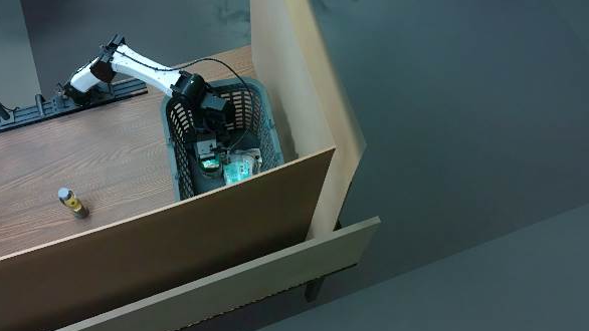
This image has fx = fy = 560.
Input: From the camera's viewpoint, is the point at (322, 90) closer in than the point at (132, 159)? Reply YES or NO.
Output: YES
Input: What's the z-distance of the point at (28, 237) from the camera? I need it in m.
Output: about 1.67 m
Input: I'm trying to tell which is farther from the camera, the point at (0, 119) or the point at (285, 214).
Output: the point at (0, 119)
